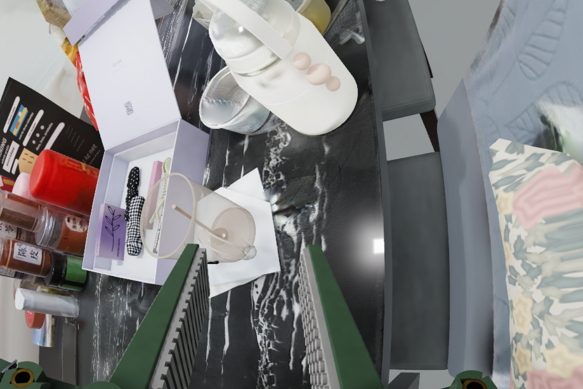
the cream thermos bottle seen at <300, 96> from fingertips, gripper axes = Right 3.7cm, then up 5.6cm, then forward 19.8cm.
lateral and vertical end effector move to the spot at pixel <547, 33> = Right 25.7cm, then up 13.4cm.
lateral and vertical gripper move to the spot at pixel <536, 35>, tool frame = Right 26.0cm, then up 13.3cm.
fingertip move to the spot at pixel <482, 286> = Right 28.4cm, then down 16.7cm, then forward 18.4cm.
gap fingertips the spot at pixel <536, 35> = 32.3cm.
